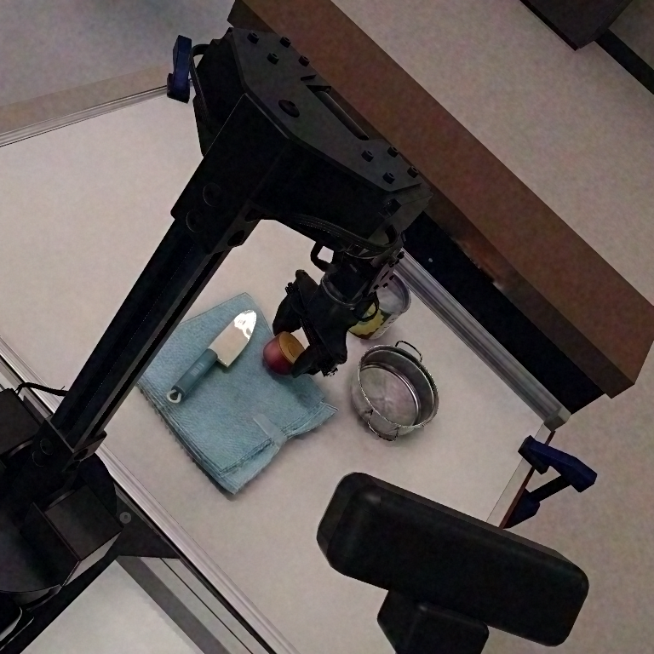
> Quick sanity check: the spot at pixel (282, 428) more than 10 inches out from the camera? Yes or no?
Yes
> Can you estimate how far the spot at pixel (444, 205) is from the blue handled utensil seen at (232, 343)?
12.2 inches
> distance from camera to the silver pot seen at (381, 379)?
29.1 inches
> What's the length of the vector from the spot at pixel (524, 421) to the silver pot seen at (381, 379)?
7.8 inches
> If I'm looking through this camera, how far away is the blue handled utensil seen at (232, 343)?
25.7 inches
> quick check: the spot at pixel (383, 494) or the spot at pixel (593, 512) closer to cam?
The spot at pixel (383, 494)
